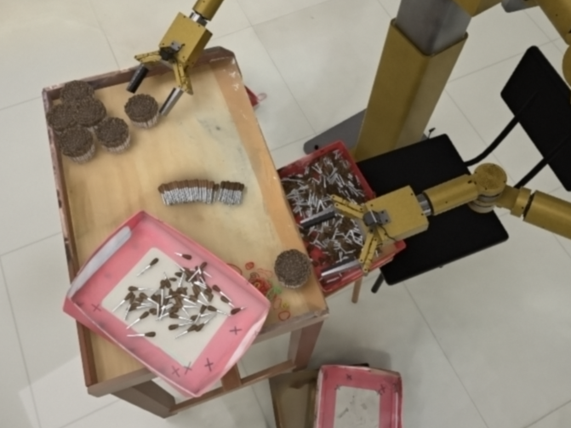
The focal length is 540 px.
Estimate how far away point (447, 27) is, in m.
1.346
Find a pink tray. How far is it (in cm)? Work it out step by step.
Location: (88, 301)
Opposite edges: (93, 251), (241, 355)
Apparent size = sqrt((241 - 93)^2 + (355 - 251)^2) = 181 px
Actual size: about 34.6 cm
Distance from the camera = focal length * actual size / apparent size = 540 * 34.6 / 181 = 103.2 cm
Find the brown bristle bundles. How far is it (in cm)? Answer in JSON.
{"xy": [59, 112], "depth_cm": 123.2}
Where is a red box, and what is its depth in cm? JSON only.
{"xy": [301, 162], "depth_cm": 142.2}
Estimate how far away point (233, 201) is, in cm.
118.3
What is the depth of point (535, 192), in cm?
103.5
